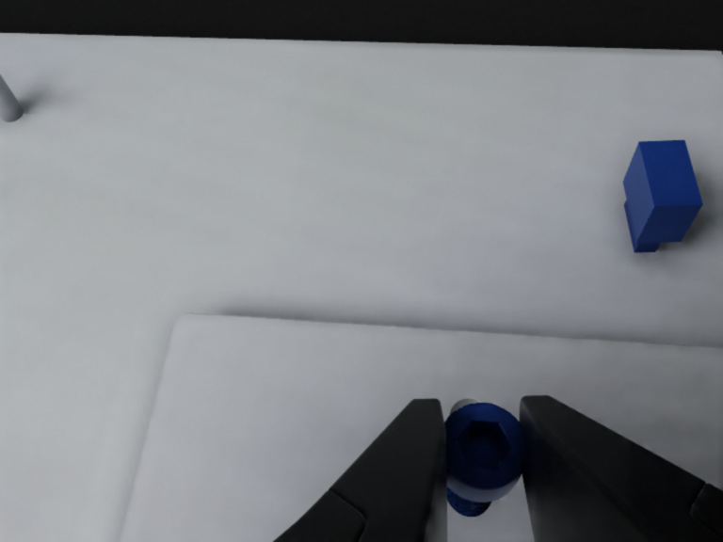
The z-distance from the camera to the small blue cylinder seen at x=491, y=470 is 10cm.
The camera depth at the blue peg seen at x=674, y=188 is 18cm.
The depth of the spot at x=194, y=363 is 18cm.
From the lens, the spot at x=278, y=310 is about 20cm away.
Along the camera's viewing axis, the spot at x=714, y=394 is 17cm out.
Of the spot at x=332, y=359 and the spot at x=160, y=85, the one farther from the camera is the spot at x=160, y=85.
The spot at x=582, y=326 has a depth from the camera of 19cm.
The camera sees the spot at x=460, y=242 at a depth of 21cm.
